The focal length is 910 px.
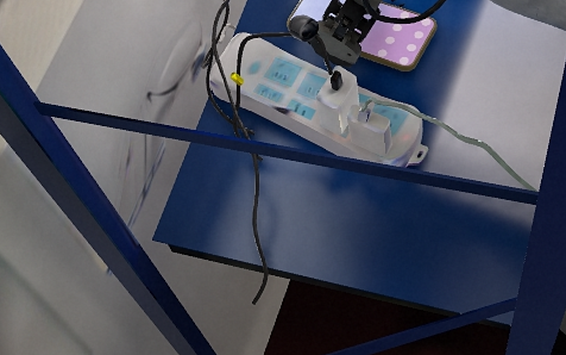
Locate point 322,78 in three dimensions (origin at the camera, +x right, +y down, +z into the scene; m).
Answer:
(0.043, -0.106, 0.960)

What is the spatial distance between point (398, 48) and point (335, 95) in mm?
144

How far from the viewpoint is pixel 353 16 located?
2.986 ft

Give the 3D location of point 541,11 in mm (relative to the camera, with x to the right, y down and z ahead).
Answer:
(208, -133, 727)

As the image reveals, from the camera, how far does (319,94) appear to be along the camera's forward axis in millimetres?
885

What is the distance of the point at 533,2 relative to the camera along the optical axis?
72.6cm

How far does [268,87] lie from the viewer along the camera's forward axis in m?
0.96

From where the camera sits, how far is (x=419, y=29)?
998mm

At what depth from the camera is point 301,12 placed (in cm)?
103.4

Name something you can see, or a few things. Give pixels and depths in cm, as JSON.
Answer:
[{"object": "white charger", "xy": [335, 104], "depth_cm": 87.8}, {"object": "charging cable", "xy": [365, 105], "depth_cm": 84.6}]

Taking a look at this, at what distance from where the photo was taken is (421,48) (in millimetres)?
984

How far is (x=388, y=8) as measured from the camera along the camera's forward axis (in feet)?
3.34

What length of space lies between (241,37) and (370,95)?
167mm

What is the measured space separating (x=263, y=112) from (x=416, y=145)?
169mm
